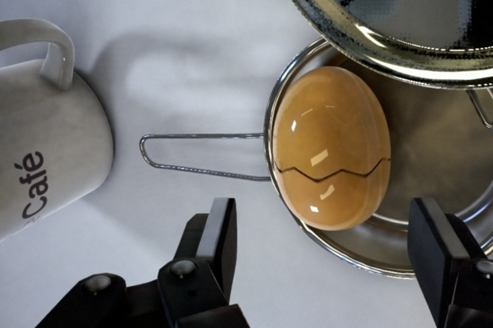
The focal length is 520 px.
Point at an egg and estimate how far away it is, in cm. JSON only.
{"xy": [322, 111], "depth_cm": 17.6}
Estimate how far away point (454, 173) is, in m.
0.205
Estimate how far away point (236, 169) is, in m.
0.255
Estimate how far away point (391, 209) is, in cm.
22.3
